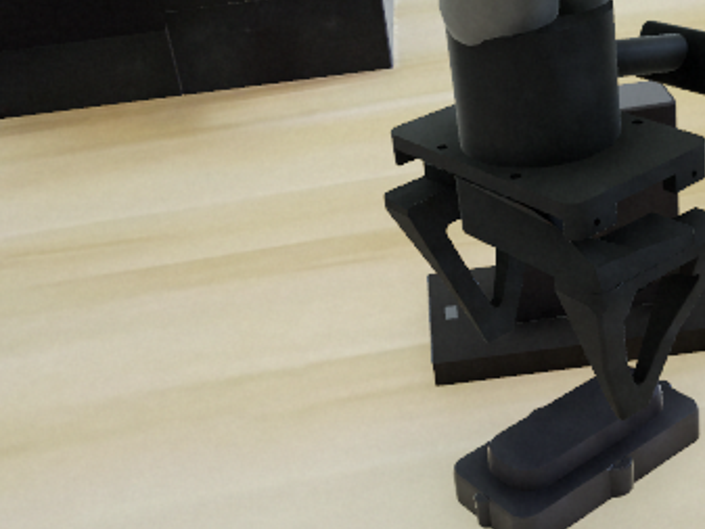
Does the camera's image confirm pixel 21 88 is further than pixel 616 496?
Yes

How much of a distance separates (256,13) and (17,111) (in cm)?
23.2

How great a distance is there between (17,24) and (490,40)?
67.5 centimetres

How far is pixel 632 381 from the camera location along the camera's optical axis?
376 millimetres

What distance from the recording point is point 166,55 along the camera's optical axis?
0.95 meters

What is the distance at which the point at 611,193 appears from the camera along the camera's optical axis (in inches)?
12.93

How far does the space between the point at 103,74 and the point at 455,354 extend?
1.857ft

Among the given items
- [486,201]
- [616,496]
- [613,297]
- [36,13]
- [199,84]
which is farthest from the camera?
[199,84]

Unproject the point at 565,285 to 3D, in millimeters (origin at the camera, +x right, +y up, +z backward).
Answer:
(68, -7, -336)

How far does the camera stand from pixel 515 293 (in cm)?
44.7

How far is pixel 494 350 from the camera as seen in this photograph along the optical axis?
505 millimetres

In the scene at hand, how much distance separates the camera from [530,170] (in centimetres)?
34.9

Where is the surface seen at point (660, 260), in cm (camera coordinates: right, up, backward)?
(9.8, 0.1, -33.6)

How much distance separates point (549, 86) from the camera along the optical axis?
0.34 m

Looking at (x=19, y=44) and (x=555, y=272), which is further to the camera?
(x=19, y=44)

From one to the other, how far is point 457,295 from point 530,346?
0.281 ft

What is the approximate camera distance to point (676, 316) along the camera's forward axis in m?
0.37

